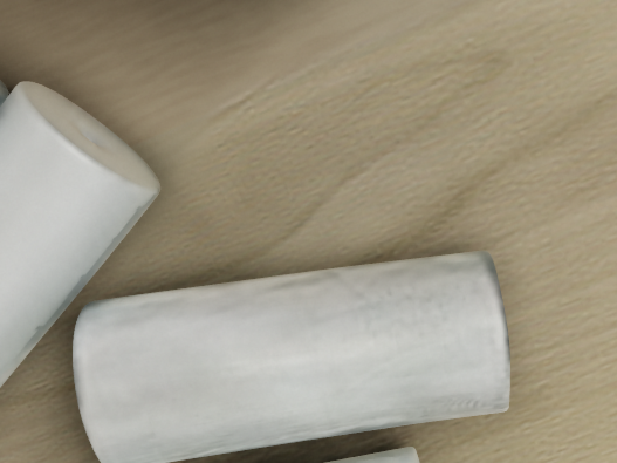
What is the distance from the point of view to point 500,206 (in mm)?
222

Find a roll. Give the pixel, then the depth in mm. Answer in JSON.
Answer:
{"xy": [427, 332], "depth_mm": 197}

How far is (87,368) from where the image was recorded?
0.655 ft

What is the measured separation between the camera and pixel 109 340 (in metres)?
0.201

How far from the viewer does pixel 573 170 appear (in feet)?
0.720

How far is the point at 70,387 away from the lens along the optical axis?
0.233 metres

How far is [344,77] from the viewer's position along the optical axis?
0.217 meters

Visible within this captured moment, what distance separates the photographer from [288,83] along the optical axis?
218mm

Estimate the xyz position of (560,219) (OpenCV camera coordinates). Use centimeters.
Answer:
(5.2, -0.2, 22.2)

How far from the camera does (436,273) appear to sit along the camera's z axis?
0.664 feet

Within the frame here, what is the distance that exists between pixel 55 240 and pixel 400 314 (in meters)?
0.063

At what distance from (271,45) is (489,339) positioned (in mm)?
72

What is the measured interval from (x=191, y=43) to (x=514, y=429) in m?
0.105

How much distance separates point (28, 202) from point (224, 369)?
0.045 meters

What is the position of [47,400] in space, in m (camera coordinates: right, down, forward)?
(-0.055, 0.036, 0.233)
